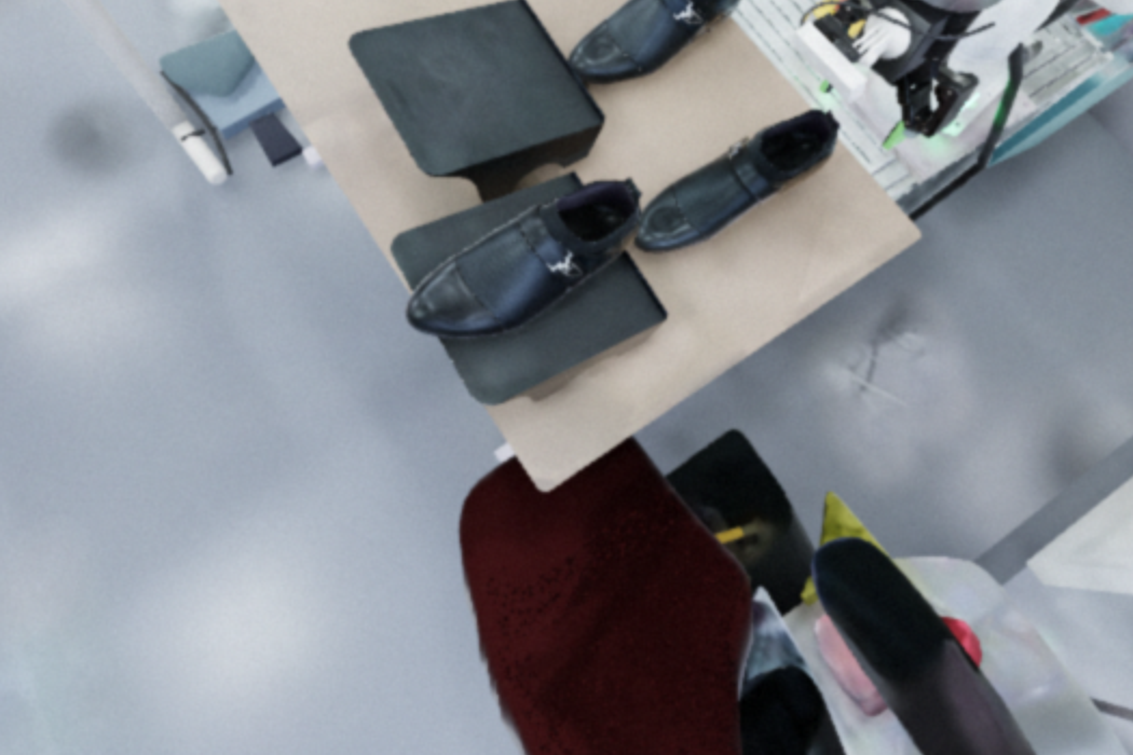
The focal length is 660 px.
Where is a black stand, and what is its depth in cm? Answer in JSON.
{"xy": [484, 93], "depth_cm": 79.1}
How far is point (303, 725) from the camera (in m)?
1.48
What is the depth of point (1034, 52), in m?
1.06
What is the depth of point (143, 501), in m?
1.60
